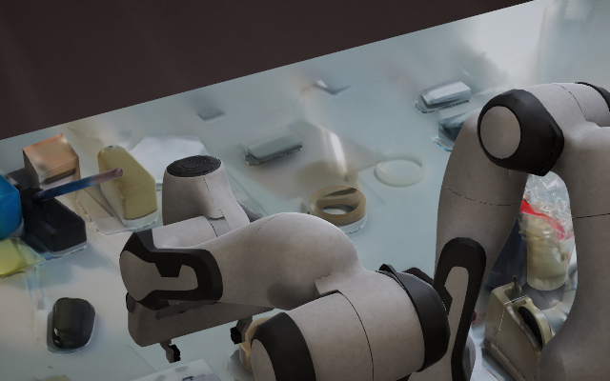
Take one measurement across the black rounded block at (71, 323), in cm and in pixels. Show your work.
Actual span ≈ 6.7 cm
Edges: (51, 323), (94, 323)
Span in the image = 94 − 51 = 43 px
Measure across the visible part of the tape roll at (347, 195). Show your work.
Actual span ≈ 9.9 cm
Edges: (315, 192), (365, 219)
Span in the image = √((365 − 315)² + (219 − 192)²) = 57 px
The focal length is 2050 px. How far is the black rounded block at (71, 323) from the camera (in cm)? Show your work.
Depth = focal length × actual span ÷ span in the image = 2050 × 6.7 ÷ 43 = 319.4 cm
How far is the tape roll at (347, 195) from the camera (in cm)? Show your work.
Depth = focal length × actual span ÷ span in the image = 2050 × 9.9 ÷ 57 = 356.1 cm
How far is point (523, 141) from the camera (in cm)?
257.4
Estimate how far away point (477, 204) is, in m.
2.713
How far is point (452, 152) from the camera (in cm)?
274.1
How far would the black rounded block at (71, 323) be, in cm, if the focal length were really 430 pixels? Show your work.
Depth = focal length × actual span ÷ span in the image = 430 × 6.7 ÷ 43 = 67.0 cm
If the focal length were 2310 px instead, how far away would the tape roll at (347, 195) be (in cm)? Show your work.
Depth = focal length × actual span ÷ span in the image = 2310 × 9.9 ÷ 57 = 401.2 cm
